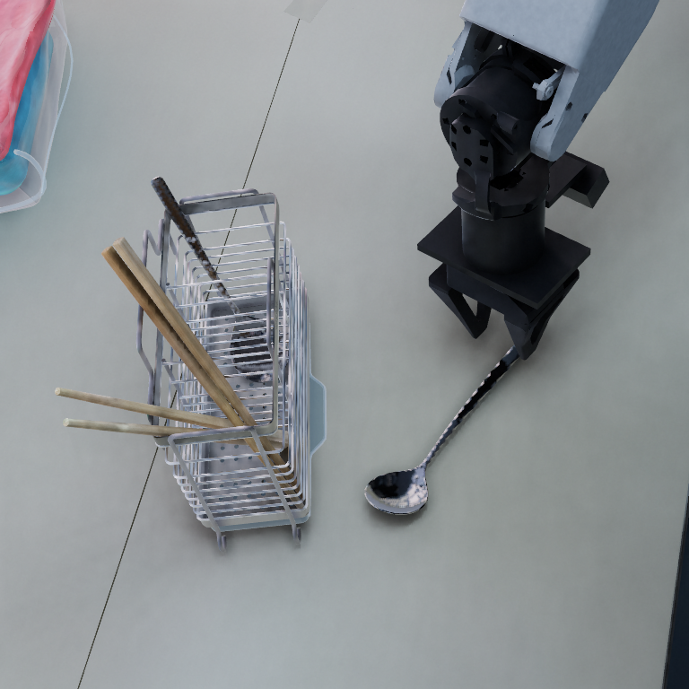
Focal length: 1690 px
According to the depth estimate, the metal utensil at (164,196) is 1214 mm from the camera.
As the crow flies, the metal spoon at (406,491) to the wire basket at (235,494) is 130 mm.
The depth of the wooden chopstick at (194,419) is 1138 mm.
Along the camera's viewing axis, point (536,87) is 1055 mm out.
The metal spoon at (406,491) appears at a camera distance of 1219 mm.
